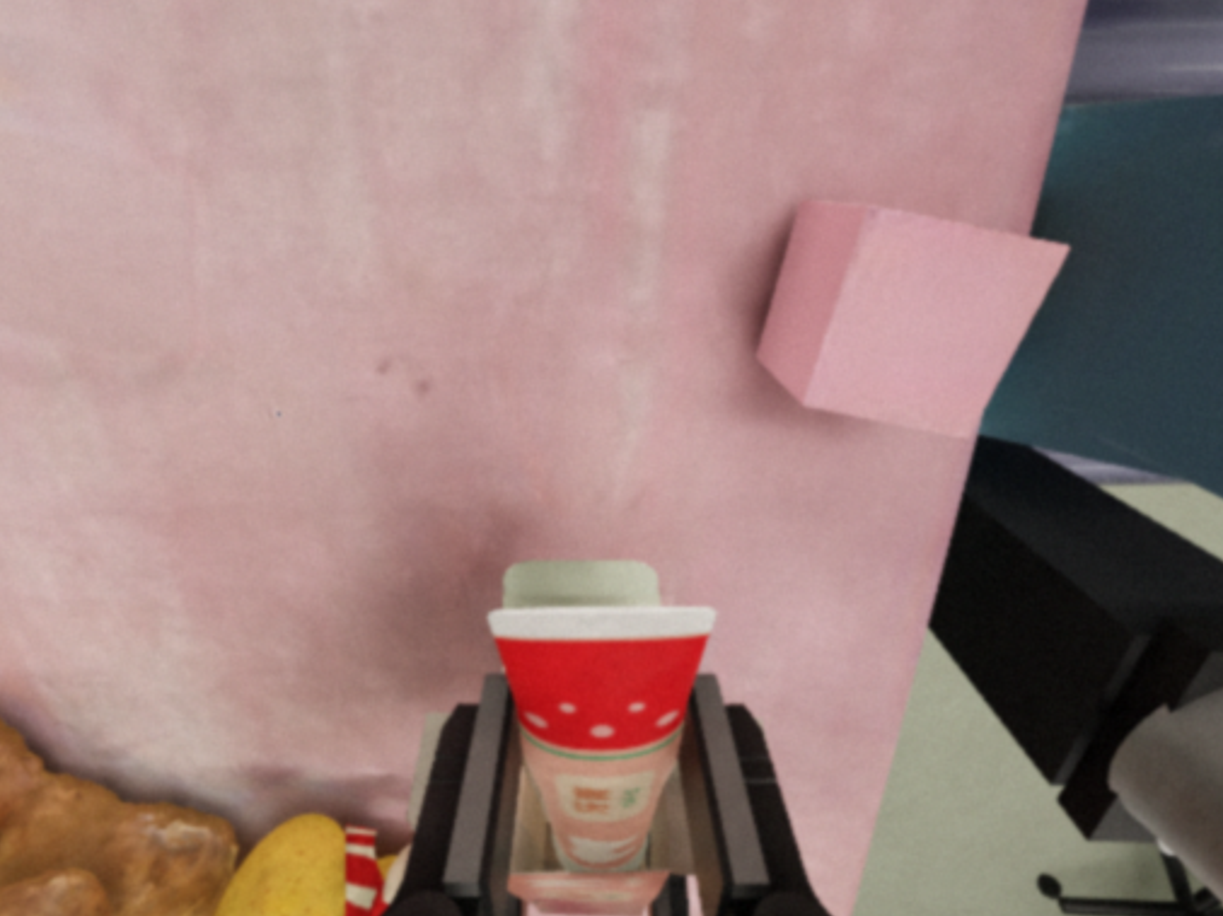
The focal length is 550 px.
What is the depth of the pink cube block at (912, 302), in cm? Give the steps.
Real size ≈ 7.2 cm
Edges: (888, 422), (930, 217)
Size in the image = sqrt((930 - 888)^2 + (422 - 217)^2) = 209 px
Depth = focal length * real size / size in the image = 550 * 7.2 / 209 = 18.9 cm
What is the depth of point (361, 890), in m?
0.343
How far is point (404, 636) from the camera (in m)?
0.333
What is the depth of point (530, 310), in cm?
25.5
